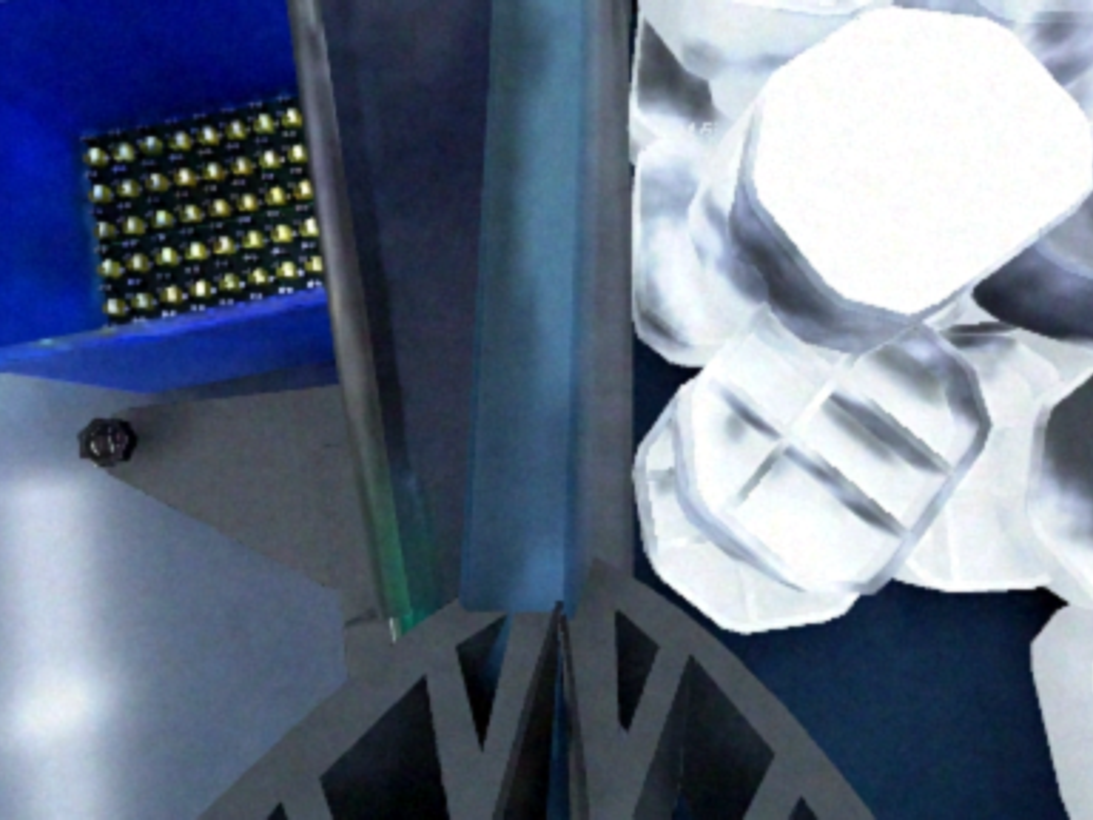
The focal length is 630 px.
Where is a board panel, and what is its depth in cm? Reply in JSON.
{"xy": [140, 192], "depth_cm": 86.1}
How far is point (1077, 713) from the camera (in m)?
0.111
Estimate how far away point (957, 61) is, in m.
0.085
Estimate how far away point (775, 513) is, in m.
0.094
